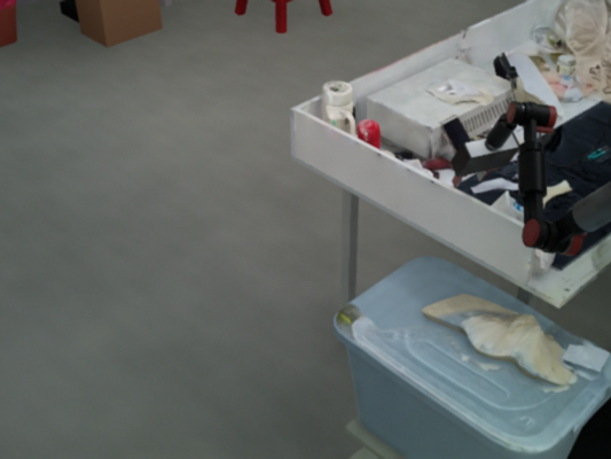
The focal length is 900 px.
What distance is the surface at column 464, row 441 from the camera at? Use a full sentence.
The surface at column 464, row 441 appears at a camera distance of 6.6 feet.
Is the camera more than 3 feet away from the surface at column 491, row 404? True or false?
true
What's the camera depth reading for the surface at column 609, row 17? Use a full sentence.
Measured from the camera, the surface at column 609, row 17 is 9.9 feet away.
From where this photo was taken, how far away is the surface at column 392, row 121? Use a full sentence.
The photo places the surface at column 392, row 121 at a depth of 8.6 feet.
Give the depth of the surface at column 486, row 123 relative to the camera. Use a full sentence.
The surface at column 486, row 123 lies at roughly 8.8 feet from the camera.
